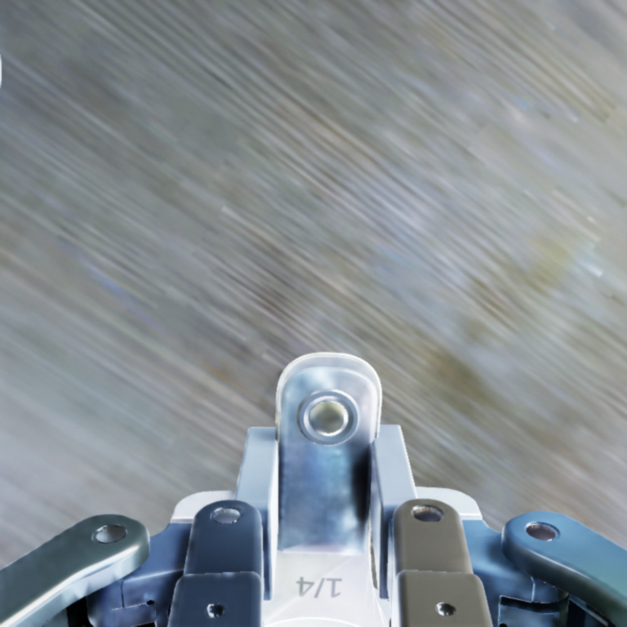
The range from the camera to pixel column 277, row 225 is 259 millimetres.
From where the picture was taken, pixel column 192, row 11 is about 243 millimetres away.
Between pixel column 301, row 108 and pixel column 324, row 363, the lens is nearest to pixel column 324, row 363.
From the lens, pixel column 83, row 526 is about 114 millimetres away.
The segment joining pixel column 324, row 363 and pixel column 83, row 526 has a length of 58 millimetres.
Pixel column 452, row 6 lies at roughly 245 millimetres from the camera.
